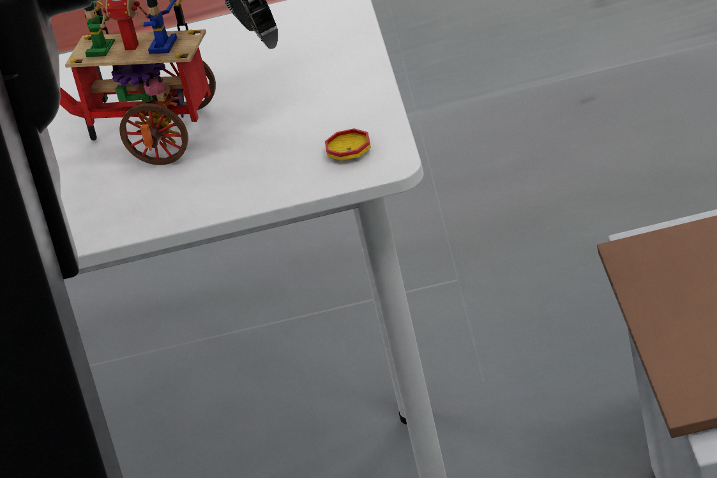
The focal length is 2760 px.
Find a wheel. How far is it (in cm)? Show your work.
Pixel: (163, 129)
Edges: (122, 118), (185, 150)
Size in the image = sqrt((185 - 122)^2 + (150 - 118)^2) = 71 px
Physical size: about 10.0 cm
Distance from the camera = focal length * physical size / size in the image = 2760 * 10.0 / 71 = 388.7 cm
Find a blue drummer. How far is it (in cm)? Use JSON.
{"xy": [154, 8], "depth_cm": 387.5}
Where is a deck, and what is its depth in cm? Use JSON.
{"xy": [130, 41], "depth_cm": 391.4}
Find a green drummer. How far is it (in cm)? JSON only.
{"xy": [99, 37], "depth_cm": 392.5}
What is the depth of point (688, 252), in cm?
405.2
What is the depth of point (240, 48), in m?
4.185
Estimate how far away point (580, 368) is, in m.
4.658
